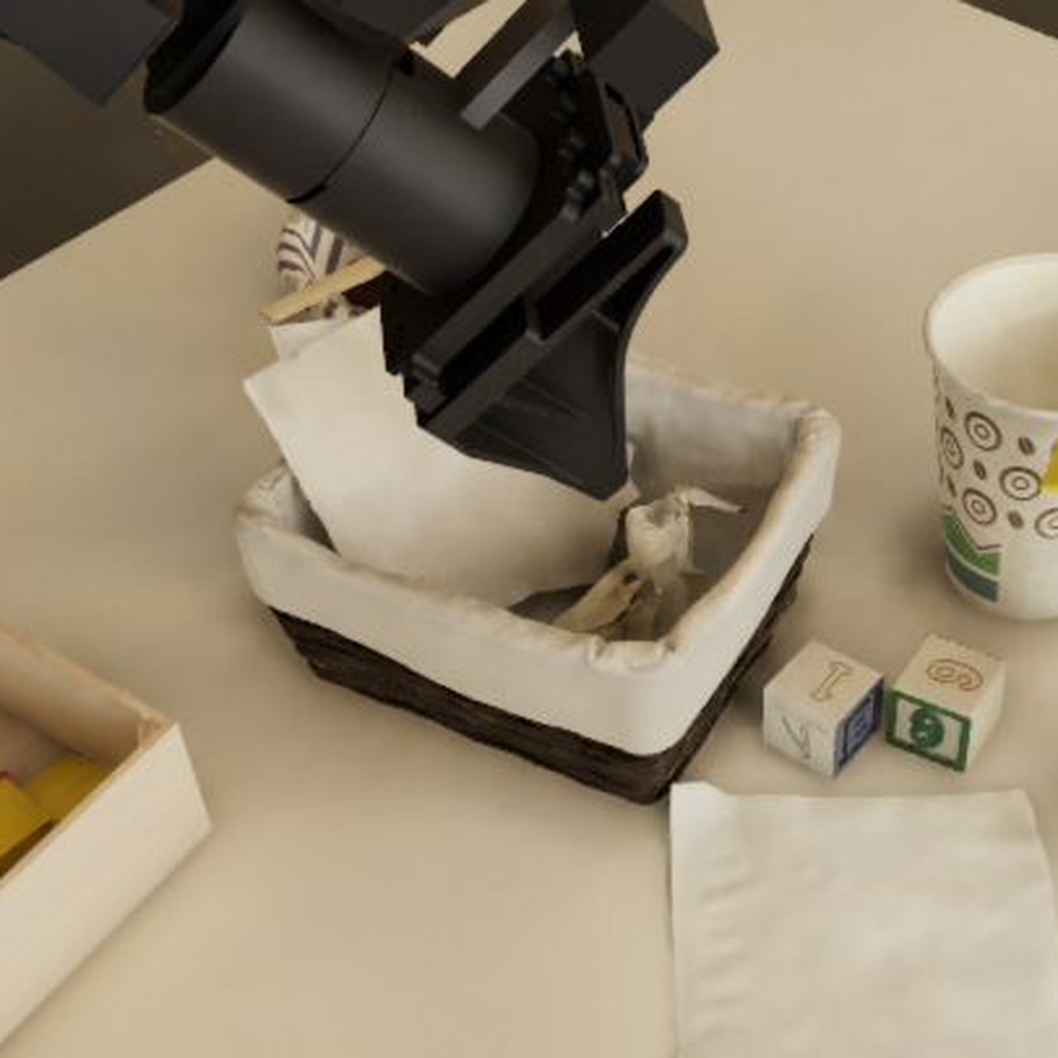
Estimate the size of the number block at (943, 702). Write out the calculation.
Real size ≈ 4.2 cm
Endpoints: (922, 758), (966, 646)
Apparent size = √((966 - 922)² + (758 - 646)²) = 120 px
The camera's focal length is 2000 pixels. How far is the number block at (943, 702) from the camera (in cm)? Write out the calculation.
Distance = focal length · real size / apparent size = 2000 · 4.2 / 120 = 70.0 cm
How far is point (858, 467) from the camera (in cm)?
81.6
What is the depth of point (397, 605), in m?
0.688
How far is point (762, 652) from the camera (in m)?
0.752
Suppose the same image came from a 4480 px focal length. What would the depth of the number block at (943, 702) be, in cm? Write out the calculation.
Distance = focal length · real size / apparent size = 4480 · 4.2 / 120 = 156.8 cm
